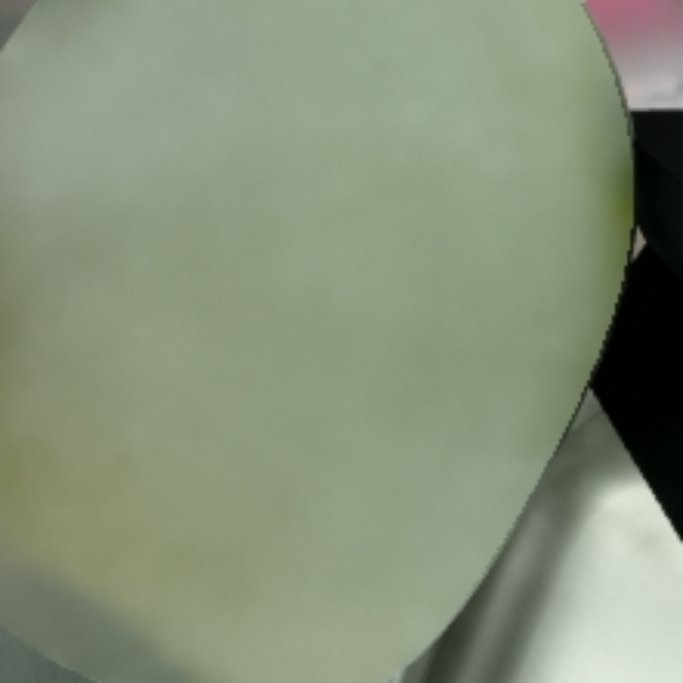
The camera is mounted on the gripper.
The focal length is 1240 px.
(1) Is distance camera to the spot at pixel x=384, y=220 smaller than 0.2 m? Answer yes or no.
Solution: Yes.
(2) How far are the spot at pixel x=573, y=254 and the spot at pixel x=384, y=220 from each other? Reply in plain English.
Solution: The Euclidean distance from the spot at pixel x=573, y=254 to the spot at pixel x=384, y=220 measures 0.013 m.
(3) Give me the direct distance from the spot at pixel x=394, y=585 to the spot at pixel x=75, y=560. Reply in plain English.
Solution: Measured point to point, the spot at pixel x=394, y=585 and the spot at pixel x=75, y=560 are 0.023 m apart.
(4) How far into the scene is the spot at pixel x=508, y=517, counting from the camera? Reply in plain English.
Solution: The spot at pixel x=508, y=517 is at a depth of 0.086 m.
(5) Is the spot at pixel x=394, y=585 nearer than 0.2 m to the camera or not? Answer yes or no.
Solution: Yes.
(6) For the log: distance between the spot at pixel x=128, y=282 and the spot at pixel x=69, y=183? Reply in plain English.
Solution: The real-world distance between the spot at pixel x=128, y=282 and the spot at pixel x=69, y=183 is approximately 0.008 m.
